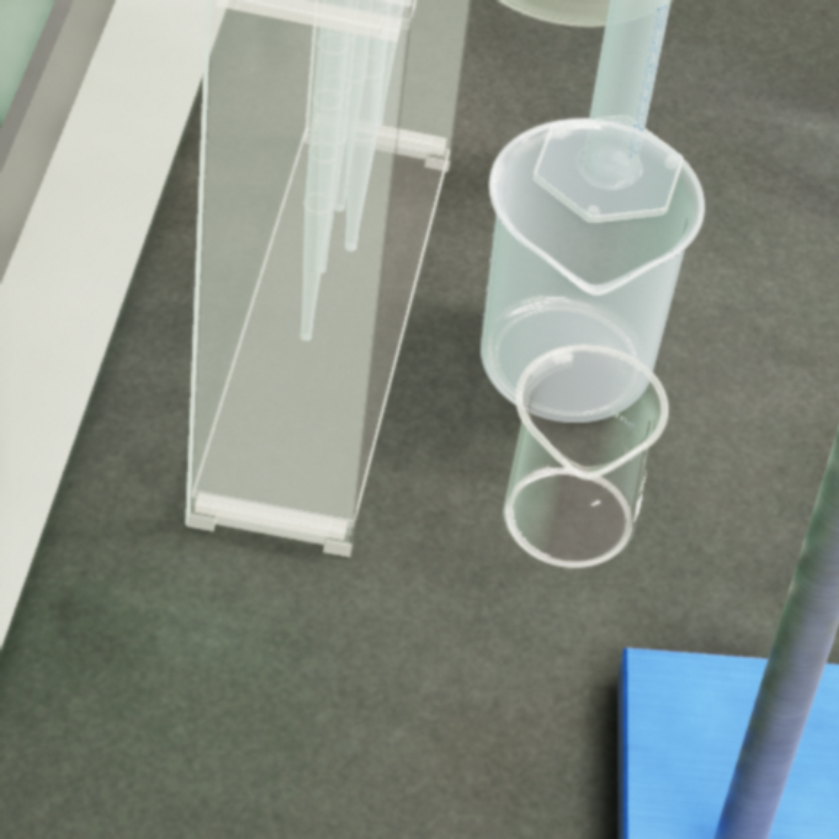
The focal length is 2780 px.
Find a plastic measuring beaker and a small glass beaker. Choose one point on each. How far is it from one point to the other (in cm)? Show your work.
Plastic measuring beaker: at (612, 185), depth ≈ 75.1 cm
Small glass beaker: at (577, 412), depth ≈ 72.5 cm
Gap across the image ≈ 6.2 cm
Depth gap = 75.1 − 72.5 = 2.6 cm
Distance = √(gap across the image² + depth gap²) = √(6.2² + 2.6²) = 6.7 cm
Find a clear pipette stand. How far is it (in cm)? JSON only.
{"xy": [344, 109], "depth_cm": 59.8}
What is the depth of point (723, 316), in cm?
79.2
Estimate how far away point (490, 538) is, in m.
0.725
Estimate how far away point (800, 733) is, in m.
0.605
